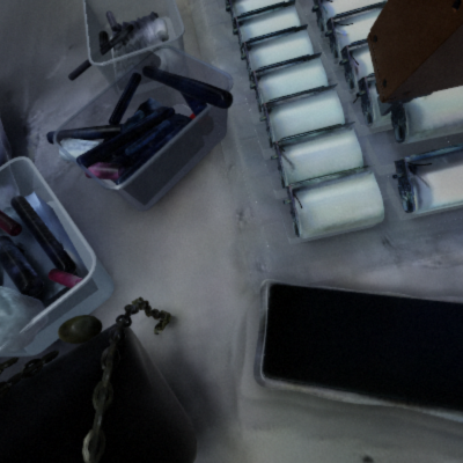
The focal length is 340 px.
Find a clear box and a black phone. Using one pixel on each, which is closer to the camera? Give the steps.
Clear box: pixel (112, 131), depth ≈ 33.8 cm
Black phone: pixel (311, 326), depth ≈ 25.1 cm
Compare the depths: 25.1 < 33.8
Closer to the camera: black phone
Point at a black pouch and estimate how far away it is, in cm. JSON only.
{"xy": [125, 409], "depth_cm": 17.2}
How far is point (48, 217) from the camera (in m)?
0.33
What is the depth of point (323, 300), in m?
0.26
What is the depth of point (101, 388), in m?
0.15
